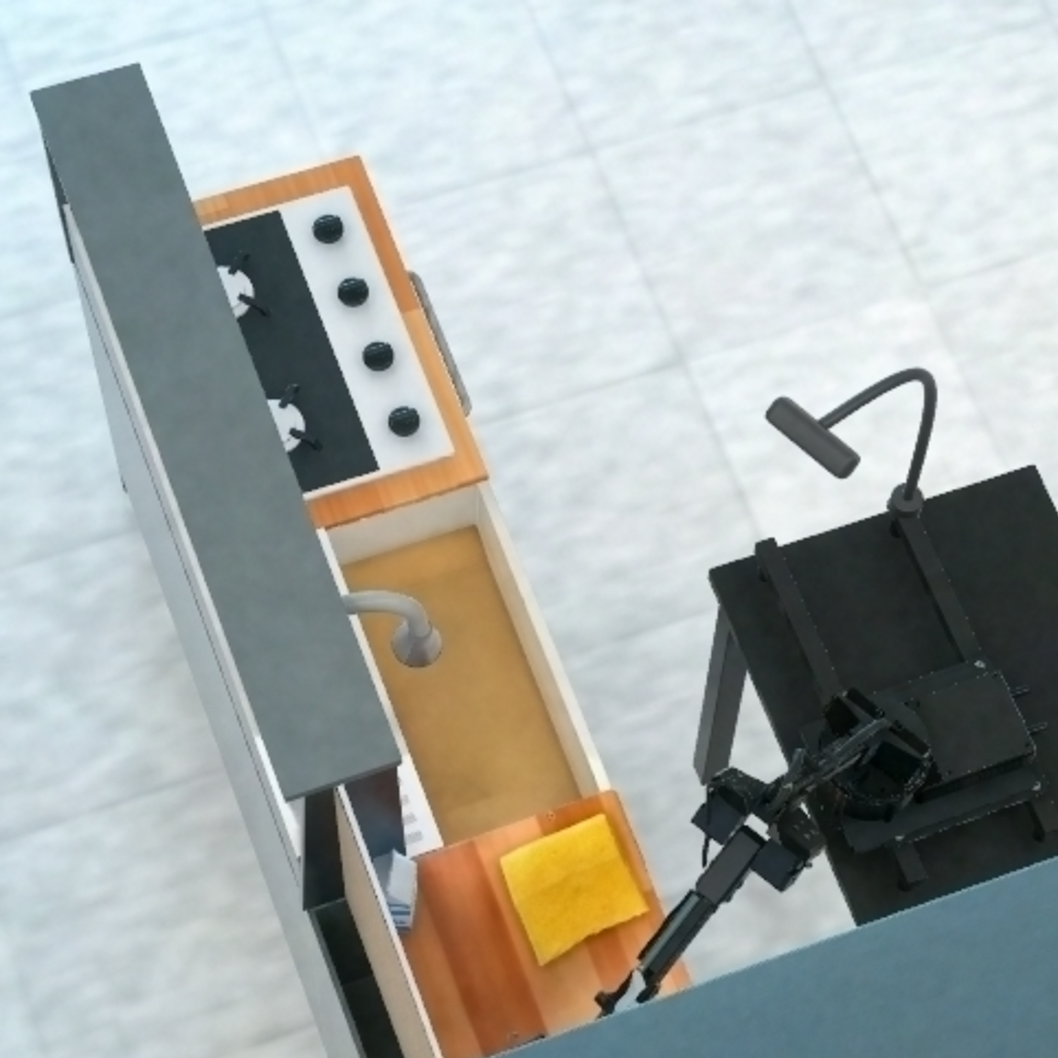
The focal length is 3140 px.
> Before I do anything, I need to know how wide the yellow cloth seen at 569,907 is.
0.11 m
> Tell me the distance from the camera to the yellow cloth seen at 569,907.
2.85 m
> What depth would a depth sensor at the camera report for the spout?
2.79 m
